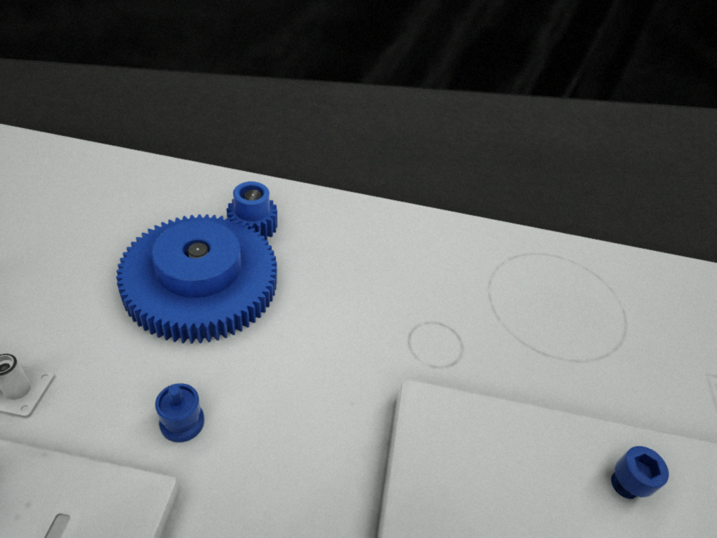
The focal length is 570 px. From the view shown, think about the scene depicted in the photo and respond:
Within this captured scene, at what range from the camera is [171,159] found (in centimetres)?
29.1

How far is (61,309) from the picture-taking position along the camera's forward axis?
0.726 feet

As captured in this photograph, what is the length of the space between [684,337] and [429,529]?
0.152 m

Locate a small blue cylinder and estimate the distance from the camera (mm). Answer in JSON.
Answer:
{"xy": [636, 465], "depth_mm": 176}

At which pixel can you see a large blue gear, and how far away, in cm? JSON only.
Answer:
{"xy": [173, 280], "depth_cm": 21.4}

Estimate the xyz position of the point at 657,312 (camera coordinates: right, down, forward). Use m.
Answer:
(0.134, 0.020, 0.254)

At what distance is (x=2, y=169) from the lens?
272 millimetres

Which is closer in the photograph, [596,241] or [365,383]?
[365,383]

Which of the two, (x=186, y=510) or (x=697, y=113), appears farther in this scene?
(x=697, y=113)

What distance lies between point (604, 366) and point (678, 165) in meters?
0.188

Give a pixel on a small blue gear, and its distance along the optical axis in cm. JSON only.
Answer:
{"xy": [240, 207], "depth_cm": 24.7}

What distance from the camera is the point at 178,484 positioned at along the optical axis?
6.93 inches

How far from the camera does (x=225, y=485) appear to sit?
0.182 meters

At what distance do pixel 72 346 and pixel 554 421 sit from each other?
0.578ft

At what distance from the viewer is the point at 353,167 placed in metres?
0.316

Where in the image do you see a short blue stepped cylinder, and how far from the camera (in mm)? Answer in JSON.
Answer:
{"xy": [171, 405], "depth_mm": 184}

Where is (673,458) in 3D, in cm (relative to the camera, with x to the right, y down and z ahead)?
(10.6, 6.4, 19.0)

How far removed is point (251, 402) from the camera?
7.99 inches

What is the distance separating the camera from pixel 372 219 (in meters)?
0.276

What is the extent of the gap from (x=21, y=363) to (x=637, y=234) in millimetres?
293

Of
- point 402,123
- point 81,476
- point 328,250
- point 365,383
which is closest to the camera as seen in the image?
point 81,476
